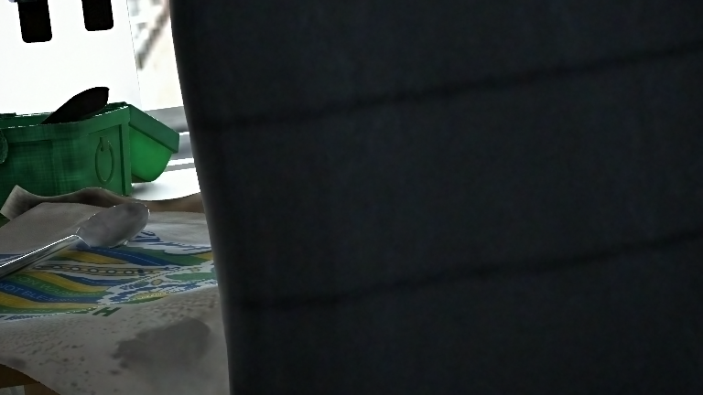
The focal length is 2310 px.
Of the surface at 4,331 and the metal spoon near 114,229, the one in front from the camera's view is the surface at 4,331.
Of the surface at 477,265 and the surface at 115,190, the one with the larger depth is the surface at 115,190.
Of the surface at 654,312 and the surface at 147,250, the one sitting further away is the surface at 147,250.
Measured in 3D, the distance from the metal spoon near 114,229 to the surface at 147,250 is 40 mm.
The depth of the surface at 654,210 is 727 mm.
